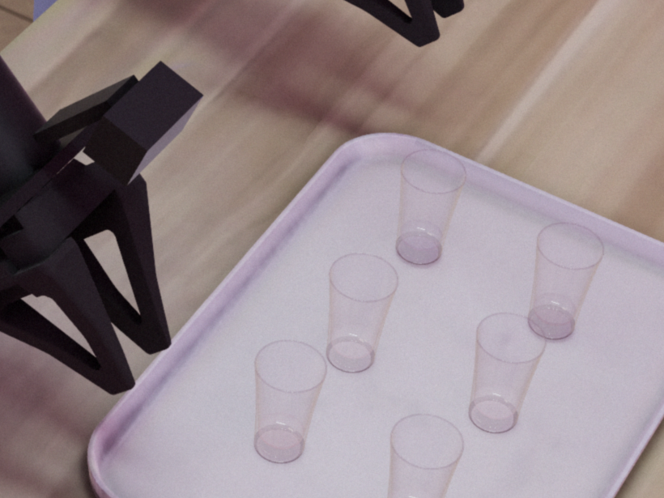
how far the clear shot glass located at (x=419, y=452) from the surface at (x=617, y=249)
[meters] A rough figure will do. Number only.
0.2
how far the surface at (x=287, y=263) from the surface at (x=587, y=122)
[meters] A rough figure will do. Number only.
0.2
how far the surface at (x=248, y=6) from the surface at (x=522, y=404)
[meters] A rough figure will do. Number only.
0.3
how far the surface at (x=338, y=477) from the surface at (x=615, y=193)
[meters] A rough figure will do. Number only.
0.3
Which sits further from the lens, the surface at (x=248, y=6) or the clear shot glass located at (x=419, y=452)?
surface at (x=248, y=6)
Is the surface at (x=522, y=404) at less than 0.6m from the camera?
Nope
